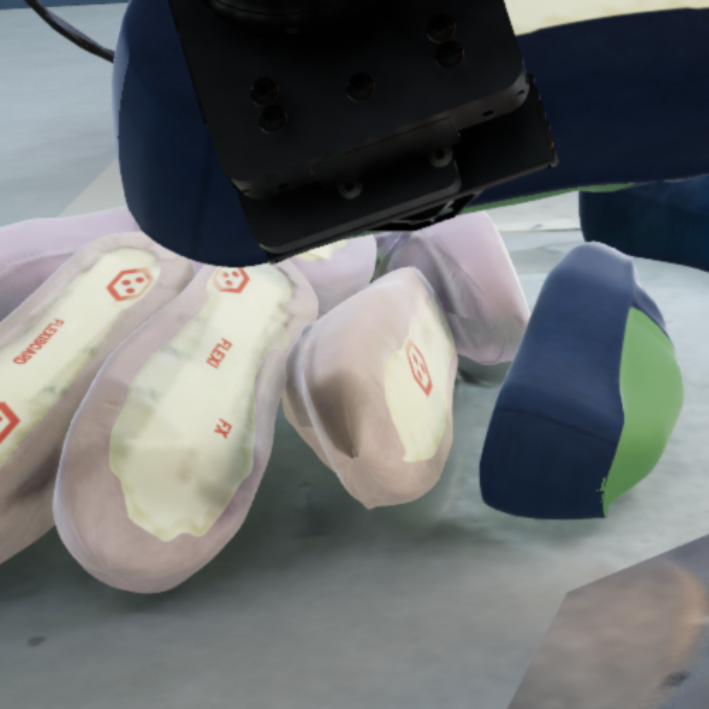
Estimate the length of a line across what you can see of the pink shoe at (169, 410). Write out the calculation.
Physical span ≈ 8.7 cm
Endpoints: (93, 380), (270, 451)
Span in the image = √((270 - 93)² + (451 - 380)²) = 191 px
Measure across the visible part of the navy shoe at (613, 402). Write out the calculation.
Physical span ≈ 8.4 cm
Endpoints: (512, 361), (673, 427)
Span in the image = √((673 - 512)² + (427 - 361)²) = 174 px
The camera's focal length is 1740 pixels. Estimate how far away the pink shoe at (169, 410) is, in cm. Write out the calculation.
Depth = focal length · physical span / span in the image = 1740 · 8.7 / 191 = 79.3 cm
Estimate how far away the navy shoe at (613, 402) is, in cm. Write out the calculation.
Depth = focal length · physical span / span in the image = 1740 · 8.4 / 174 = 84.0 cm
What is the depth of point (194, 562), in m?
0.754
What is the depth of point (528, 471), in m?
0.779
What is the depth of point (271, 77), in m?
0.356
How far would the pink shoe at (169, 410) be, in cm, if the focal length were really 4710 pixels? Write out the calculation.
Depth = focal length · physical span / span in the image = 4710 · 8.7 / 191 = 214.5 cm
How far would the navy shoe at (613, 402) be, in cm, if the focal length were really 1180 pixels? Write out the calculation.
Depth = focal length · physical span / span in the image = 1180 · 8.4 / 174 = 57.0 cm
